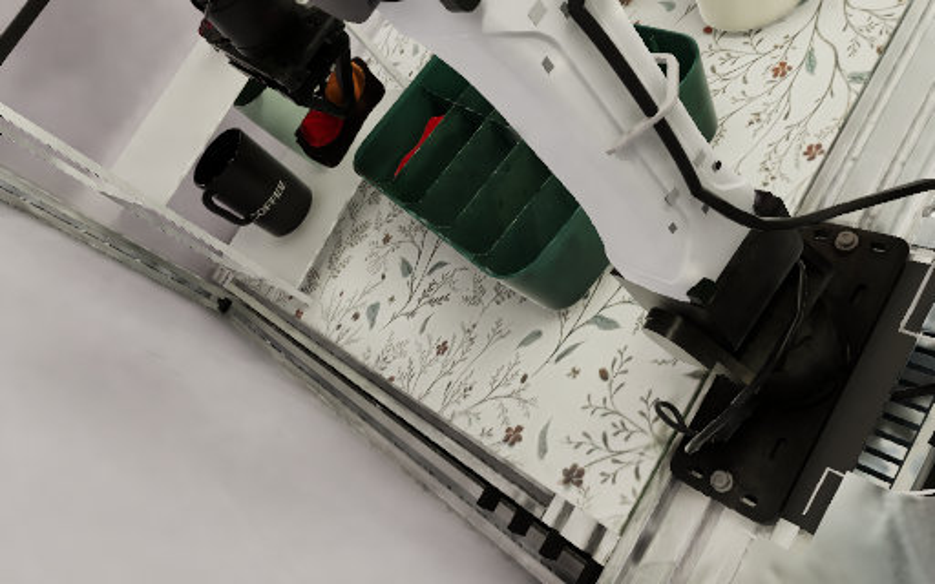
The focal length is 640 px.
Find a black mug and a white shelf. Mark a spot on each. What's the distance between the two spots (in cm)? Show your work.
Black mug: pixel (289, 199), depth ~ 75.7 cm
White shelf: pixel (157, 159), depth ~ 67.1 cm
Offset across the image ~ 11.7 cm
Depth offset = 75.7 - 67.1 = 8.6 cm
Straight-line distance = sqrt(offset across the image**2 + depth offset**2) = sqrt(11.7**2 + 8.6**2) = 14.5 cm
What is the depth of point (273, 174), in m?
0.74
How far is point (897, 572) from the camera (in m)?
0.34
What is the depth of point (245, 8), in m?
0.43
